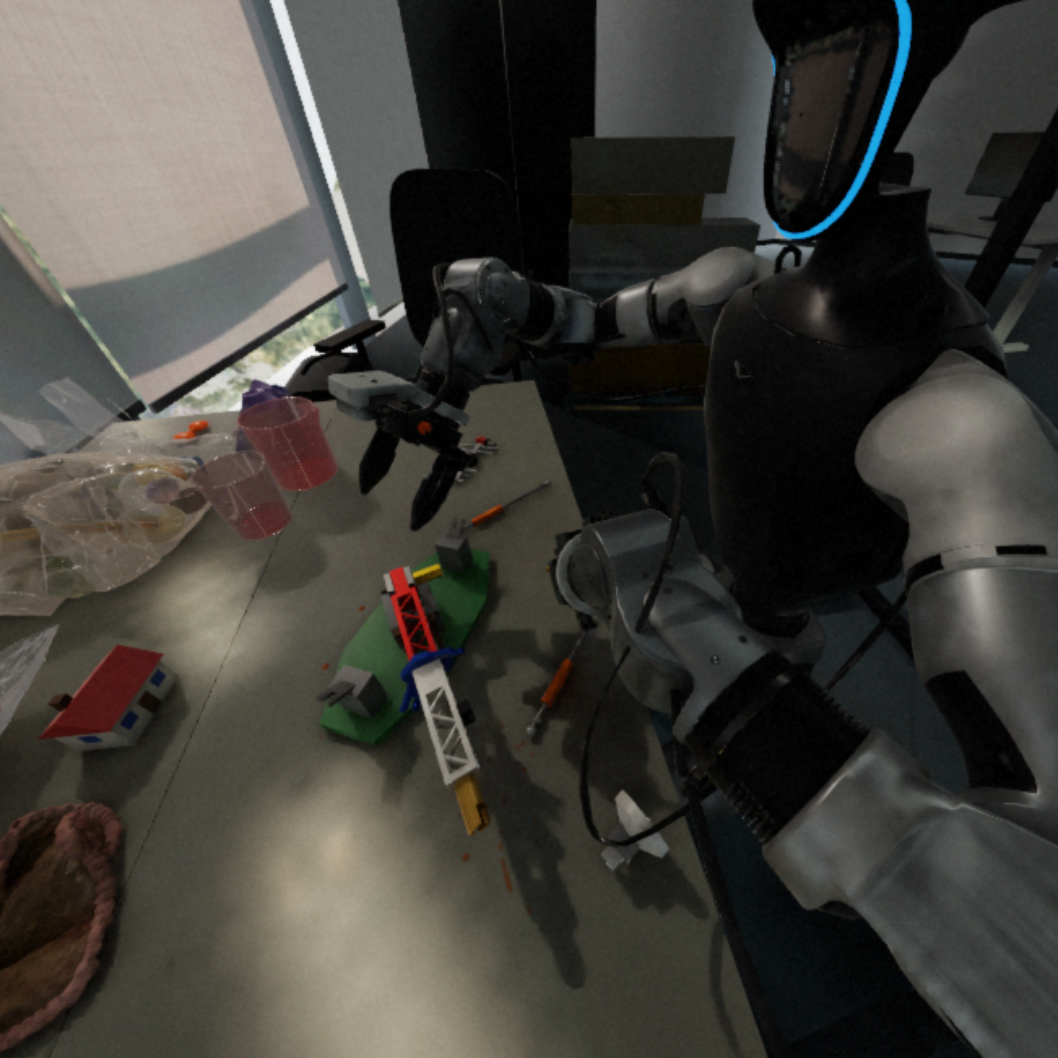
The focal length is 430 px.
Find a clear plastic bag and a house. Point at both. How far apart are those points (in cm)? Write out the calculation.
Clear plastic bag: pixel (62, 502), depth ≈ 44.9 cm
House: pixel (90, 711), depth ≈ 34.8 cm
Offset across the image ≈ 22.4 cm
Depth offset = 44.9 − 34.8 = 10.1 cm
Distance = √(offset across the image² + depth offset²) = √(22.4² + 10.1²) = 24.6 cm
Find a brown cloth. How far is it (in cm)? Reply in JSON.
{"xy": [5, 995], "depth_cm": 25.4}
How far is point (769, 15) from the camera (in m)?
0.22
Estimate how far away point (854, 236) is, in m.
0.26
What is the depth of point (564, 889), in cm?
29.8
